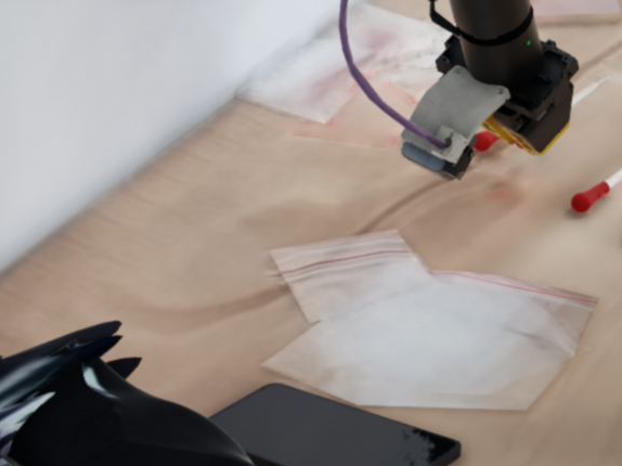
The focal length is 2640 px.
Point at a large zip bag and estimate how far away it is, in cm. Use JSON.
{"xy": [411, 329], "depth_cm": 188.7}
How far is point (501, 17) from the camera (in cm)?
188.3
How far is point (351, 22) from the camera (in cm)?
223.6
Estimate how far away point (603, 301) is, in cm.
192.1
